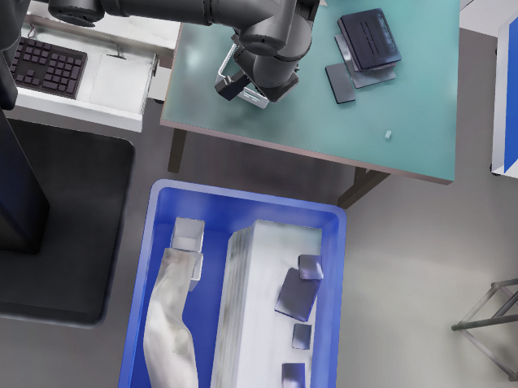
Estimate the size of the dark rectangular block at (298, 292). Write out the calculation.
Real size ≈ 10.2 cm
Edge pixels: (290, 317), (303, 279)
Size in pixels = √((303 - 290)² + (317 - 279)²) = 40 px
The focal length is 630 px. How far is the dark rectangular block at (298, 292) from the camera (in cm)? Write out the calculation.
Distance = focal length × real size / size in pixels = 630 × 10.2 / 40 = 160.7 cm
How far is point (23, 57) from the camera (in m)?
1.527
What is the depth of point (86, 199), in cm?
191.0
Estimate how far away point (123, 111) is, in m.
1.517
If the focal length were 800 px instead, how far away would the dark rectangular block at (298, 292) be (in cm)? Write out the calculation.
Distance = focal length × real size / size in pixels = 800 × 10.2 / 40 = 204.0 cm
